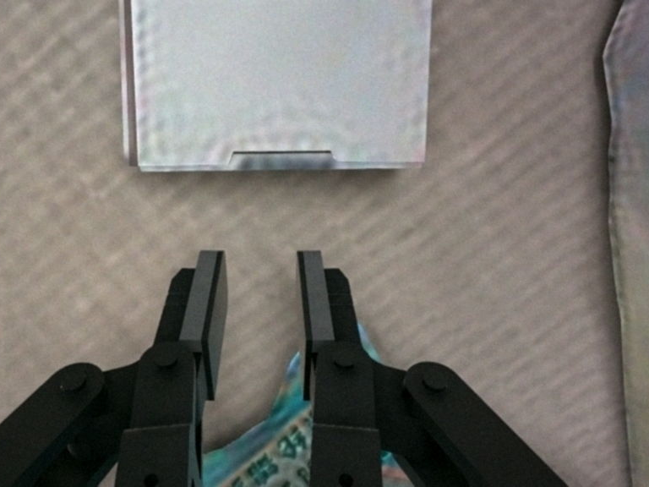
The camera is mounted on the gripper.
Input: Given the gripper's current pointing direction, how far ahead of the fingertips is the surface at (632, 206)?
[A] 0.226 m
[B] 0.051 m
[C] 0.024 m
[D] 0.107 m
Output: [B] 0.051 m
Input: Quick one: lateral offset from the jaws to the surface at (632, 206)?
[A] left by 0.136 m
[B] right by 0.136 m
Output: [B] right by 0.136 m
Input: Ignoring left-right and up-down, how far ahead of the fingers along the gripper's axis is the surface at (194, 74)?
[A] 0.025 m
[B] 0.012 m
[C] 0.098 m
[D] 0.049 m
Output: [D] 0.049 m
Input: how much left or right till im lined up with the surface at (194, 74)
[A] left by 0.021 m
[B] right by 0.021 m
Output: [A] left by 0.021 m
